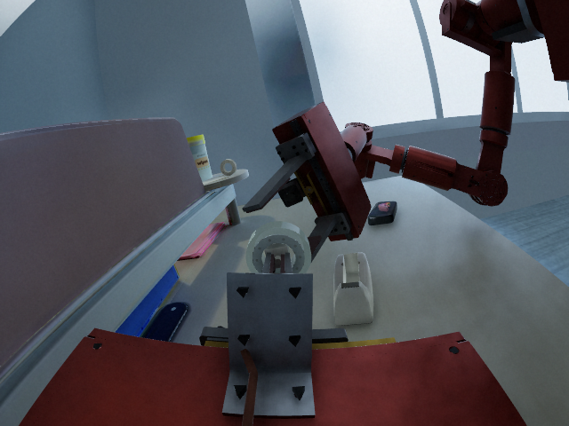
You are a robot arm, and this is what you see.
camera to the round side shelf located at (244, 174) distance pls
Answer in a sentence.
The distance from the camera to the round side shelf located at (244, 174) comes out to 67.0 centimeters.
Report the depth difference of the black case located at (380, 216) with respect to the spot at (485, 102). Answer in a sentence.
Seen from the camera, the black case located at (380, 216) lies further off than the spot at (485, 102) by about 18.7 centimeters.
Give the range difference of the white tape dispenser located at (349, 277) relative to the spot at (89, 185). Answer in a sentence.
From the viewpoint, the white tape dispenser located at (349, 277) is farther than the spot at (89, 185) by approximately 12.5 centimeters.
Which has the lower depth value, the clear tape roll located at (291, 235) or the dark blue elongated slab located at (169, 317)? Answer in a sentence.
Measured from the camera, the closer of the clear tape roll located at (291, 235) and the dark blue elongated slab located at (169, 317) is the clear tape roll.
